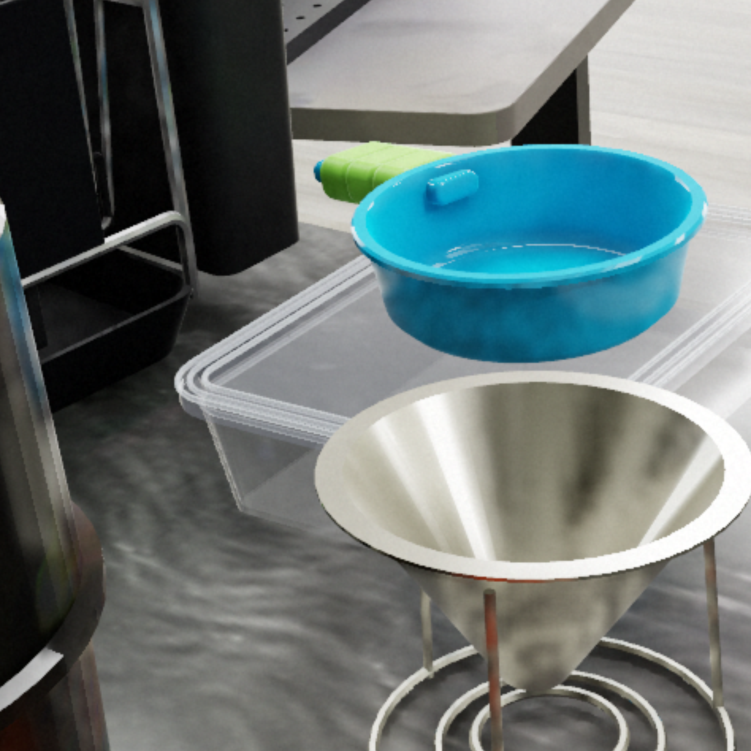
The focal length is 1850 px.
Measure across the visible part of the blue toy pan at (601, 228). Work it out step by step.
Actual span: about 10.6 cm
Edge pixels: (359, 250), (687, 255)
Span in pixels = sqrt((687 - 359)^2 + (255 - 250)^2) = 328 px
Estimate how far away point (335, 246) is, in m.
0.825
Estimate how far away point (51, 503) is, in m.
0.347
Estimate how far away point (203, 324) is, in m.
0.768
